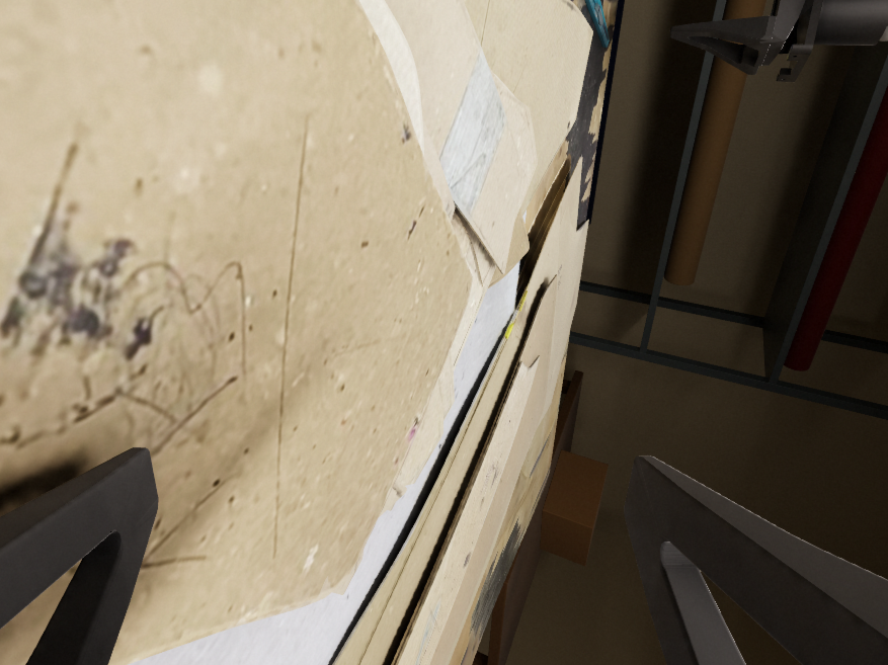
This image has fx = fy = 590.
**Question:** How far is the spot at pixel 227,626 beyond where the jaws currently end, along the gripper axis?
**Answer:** approximately 3.0 centimeters

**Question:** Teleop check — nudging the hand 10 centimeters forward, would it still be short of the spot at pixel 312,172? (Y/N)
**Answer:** N

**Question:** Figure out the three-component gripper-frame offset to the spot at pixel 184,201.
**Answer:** 4.1 centimeters left, then 4.6 centimeters up, then 2.5 centimeters forward

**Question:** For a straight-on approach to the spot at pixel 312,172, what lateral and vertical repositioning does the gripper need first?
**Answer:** 2.0 centimeters left, then 4.4 centimeters up

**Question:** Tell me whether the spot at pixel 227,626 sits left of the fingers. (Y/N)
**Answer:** Y

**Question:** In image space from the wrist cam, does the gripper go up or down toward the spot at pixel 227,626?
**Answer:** down

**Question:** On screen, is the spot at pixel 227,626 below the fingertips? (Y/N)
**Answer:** Y

